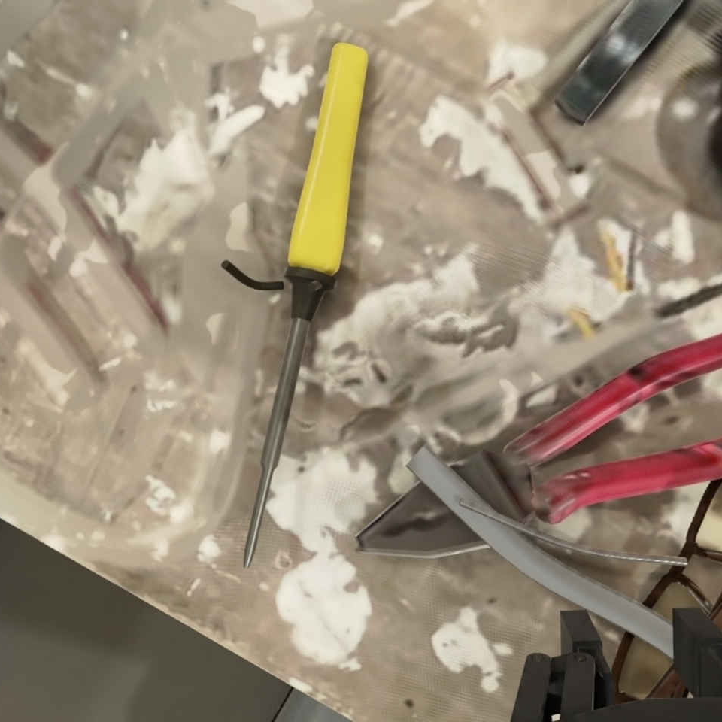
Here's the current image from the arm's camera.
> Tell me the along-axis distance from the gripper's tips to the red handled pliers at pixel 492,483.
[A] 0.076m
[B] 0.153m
[A]
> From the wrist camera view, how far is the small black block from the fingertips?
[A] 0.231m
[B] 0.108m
[A]
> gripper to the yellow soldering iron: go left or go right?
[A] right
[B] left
[B]
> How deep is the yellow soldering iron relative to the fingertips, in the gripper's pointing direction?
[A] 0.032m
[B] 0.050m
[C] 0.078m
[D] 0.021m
[C]
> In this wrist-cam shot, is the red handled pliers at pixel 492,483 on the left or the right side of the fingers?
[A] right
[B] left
[B]
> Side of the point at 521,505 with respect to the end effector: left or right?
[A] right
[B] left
[B]
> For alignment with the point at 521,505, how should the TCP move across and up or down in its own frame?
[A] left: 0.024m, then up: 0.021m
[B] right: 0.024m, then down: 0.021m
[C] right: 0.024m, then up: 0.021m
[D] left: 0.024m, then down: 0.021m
[A]
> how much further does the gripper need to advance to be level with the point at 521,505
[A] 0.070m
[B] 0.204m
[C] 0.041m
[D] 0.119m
[A]
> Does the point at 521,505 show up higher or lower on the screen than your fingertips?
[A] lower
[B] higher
[B]
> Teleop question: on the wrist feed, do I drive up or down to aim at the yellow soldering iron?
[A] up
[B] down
[A]
